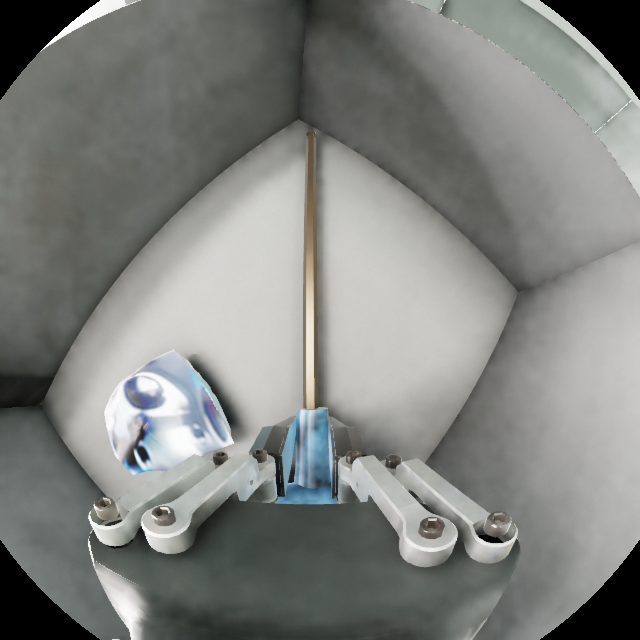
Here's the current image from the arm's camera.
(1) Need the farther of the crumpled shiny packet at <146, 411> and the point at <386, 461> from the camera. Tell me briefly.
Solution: Probably the crumpled shiny packet at <146, 411>.
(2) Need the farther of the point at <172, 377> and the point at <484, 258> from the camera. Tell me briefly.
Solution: Probably the point at <484, 258>.
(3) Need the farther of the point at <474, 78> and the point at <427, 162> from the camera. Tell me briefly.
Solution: Probably the point at <427, 162>.
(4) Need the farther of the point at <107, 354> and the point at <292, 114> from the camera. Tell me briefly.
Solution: Probably the point at <292, 114>.
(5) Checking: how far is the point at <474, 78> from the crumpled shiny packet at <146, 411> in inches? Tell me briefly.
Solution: Around 10.1 inches, point to point.
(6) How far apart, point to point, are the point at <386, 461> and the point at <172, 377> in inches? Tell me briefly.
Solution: About 4.6 inches apart.
